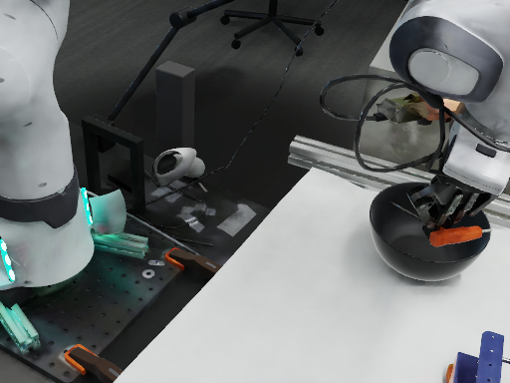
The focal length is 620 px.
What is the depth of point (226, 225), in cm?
108.0
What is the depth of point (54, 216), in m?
0.817
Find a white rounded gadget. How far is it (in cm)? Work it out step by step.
Position in the image: (195, 170)
Edge pixels: (152, 171), (200, 159)
Size in the image = √((200 − 152)² + (171 − 159)²) = 49 px
Real size ≈ 9.1 cm
Distance = focal length × real size ÷ size in the image = 620 × 9.1 ÷ 49 = 115.1 cm
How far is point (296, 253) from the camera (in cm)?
90.0
